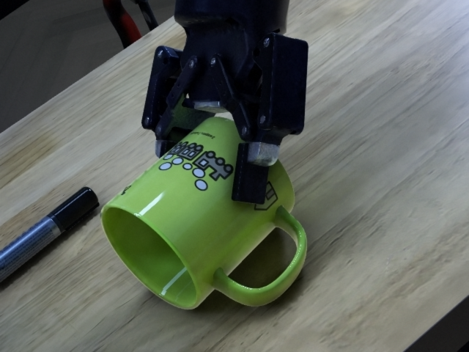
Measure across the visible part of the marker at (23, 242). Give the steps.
Actual size ≈ 1.8 cm
Opposite edges: (18, 236), (33, 255)
Size in the image = sqrt((33 - 18)^2 + (255 - 236)^2) = 24 px
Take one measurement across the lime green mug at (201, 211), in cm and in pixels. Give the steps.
Actual size ≈ 11.4 cm
Opposite edges: (157, 160), (275, 299)
Size in the image = sqrt((275 - 157)^2 + (299 - 160)^2) = 182 px
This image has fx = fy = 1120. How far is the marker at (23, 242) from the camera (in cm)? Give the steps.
Depth = focal length * actual size / size in the image = 1120 * 1.8 / 24 = 84.0 cm
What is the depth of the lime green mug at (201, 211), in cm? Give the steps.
Depth = focal length * actual size / size in the image = 1120 * 11.4 / 182 = 70.2 cm
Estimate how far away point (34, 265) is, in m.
0.824
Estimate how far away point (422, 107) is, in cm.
80.2
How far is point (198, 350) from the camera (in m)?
0.686
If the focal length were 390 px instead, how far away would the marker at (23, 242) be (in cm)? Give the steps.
Depth = focal length * actual size / size in the image = 390 * 1.8 / 24 = 29.2 cm
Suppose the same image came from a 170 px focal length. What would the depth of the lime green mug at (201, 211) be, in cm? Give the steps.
Depth = focal length * actual size / size in the image = 170 * 11.4 / 182 = 10.6 cm
